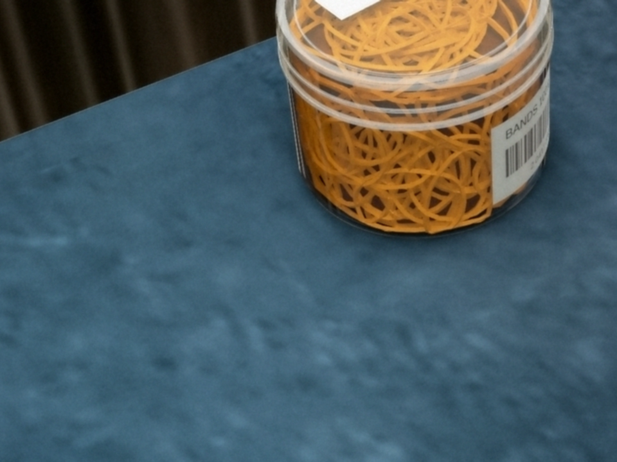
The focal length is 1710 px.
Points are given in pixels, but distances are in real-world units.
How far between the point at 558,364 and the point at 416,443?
0.049 meters

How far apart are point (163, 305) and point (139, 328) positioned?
0.011 meters

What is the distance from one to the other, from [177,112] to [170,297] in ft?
0.282

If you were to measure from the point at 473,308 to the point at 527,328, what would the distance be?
1.8 centimetres

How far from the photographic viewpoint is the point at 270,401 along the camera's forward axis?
492mm

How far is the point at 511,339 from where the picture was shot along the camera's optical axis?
0.500 meters

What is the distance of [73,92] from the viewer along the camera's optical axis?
0.948 meters

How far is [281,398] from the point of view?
49.3 centimetres

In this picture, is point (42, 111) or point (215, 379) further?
point (42, 111)

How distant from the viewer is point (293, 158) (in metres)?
0.563

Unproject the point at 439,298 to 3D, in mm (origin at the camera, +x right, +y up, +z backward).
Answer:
(40, -20, -514)

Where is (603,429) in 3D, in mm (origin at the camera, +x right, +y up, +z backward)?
(82, -55, -474)

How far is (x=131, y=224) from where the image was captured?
0.549m

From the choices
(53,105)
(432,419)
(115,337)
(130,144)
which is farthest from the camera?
(53,105)

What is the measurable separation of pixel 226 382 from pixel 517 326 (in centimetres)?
8.7

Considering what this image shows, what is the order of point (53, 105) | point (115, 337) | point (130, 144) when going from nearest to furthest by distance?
1. point (115, 337)
2. point (130, 144)
3. point (53, 105)

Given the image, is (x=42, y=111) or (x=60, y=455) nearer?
(x=60, y=455)

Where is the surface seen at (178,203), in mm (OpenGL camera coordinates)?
(-42, 9, -554)

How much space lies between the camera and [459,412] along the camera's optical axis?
19.01 inches

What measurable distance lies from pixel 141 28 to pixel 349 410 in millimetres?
492

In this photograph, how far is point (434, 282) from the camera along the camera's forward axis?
518mm

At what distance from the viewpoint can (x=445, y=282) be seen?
1.700ft

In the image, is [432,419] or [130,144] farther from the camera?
[130,144]
